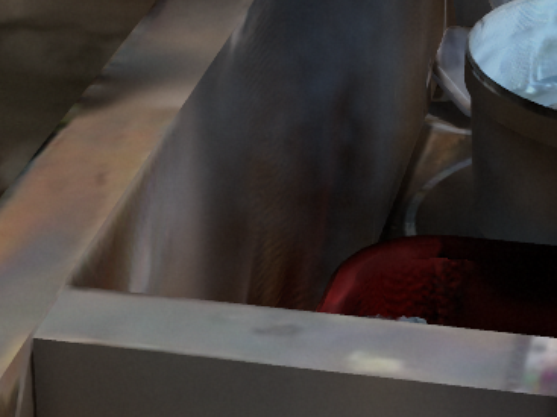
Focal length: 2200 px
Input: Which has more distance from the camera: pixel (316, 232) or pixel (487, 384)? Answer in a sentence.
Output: Pixel (316, 232) is farther.
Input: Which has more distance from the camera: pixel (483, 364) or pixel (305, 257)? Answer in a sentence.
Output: Pixel (305, 257) is farther.
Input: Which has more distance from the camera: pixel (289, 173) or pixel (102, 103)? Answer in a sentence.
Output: Pixel (289, 173) is farther.
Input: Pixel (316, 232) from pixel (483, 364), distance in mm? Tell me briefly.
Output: Looks like 235mm.
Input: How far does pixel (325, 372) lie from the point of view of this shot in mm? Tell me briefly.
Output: Depth: 332mm.
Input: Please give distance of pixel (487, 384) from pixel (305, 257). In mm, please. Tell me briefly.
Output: Close to 230mm.
